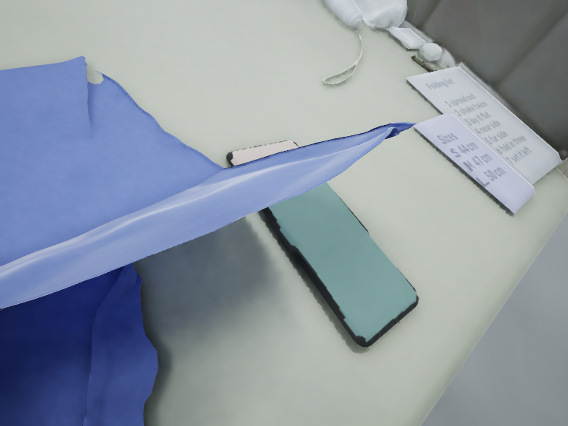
I'd like the distance from the camera to the white paper card seen at column 470, row 102.
Maybe 537 millimetres.

Quick one: depth of the small leaflet seen at column 507, row 190?
428 millimetres.

Distance of the flat white block seen at column 416, row 42 from the lens?
I'd say 615 millimetres.

which of pixel column 359, row 24 and the smartphone seen at column 364, row 275 does the camera see from farther away
pixel column 359, row 24

